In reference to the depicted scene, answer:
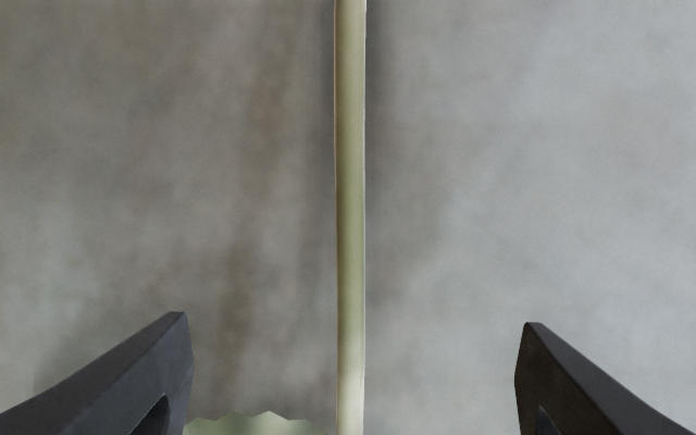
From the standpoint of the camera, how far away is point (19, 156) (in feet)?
0.45

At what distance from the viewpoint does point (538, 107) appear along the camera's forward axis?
0.13m

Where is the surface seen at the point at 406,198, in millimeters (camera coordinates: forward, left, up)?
(136, -12, 4)

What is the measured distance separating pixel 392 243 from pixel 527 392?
46mm

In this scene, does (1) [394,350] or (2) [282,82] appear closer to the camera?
(2) [282,82]

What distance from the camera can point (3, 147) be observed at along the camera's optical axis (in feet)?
0.44

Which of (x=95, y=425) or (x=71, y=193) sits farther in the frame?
(x=71, y=193)

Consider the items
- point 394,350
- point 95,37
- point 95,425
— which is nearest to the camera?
point 95,425

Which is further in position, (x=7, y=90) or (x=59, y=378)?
(x=59, y=378)

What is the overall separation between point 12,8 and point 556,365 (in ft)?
0.38

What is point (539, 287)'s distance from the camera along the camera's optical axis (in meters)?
0.14

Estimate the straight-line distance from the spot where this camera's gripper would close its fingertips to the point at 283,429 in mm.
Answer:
25

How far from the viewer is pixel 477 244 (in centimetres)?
14.1

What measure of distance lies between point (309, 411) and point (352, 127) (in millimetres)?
86

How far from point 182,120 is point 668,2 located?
95mm

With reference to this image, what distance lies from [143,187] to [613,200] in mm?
100

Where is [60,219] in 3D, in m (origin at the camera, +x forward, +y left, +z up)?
(0.142, 0.064, 0.000)

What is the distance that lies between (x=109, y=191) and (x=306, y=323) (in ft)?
0.17

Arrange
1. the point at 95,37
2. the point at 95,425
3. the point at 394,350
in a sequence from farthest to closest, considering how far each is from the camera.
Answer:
1. the point at 394,350
2. the point at 95,37
3. the point at 95,425

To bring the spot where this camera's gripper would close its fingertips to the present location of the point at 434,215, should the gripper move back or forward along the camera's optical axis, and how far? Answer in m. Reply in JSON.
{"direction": "forward", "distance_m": 0.023}

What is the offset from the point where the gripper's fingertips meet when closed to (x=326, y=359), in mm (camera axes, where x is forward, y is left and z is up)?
(41, 6, -12)

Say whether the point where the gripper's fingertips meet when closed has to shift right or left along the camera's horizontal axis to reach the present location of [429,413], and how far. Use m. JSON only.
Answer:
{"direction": "right", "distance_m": 0.019}

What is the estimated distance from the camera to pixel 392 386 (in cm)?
15.9

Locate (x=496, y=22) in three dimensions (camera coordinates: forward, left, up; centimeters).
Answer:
(12.0, -2.8, 3.6)

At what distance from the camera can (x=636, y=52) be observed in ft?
0.40

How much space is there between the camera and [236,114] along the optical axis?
0.13 metres

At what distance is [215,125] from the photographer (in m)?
0.13
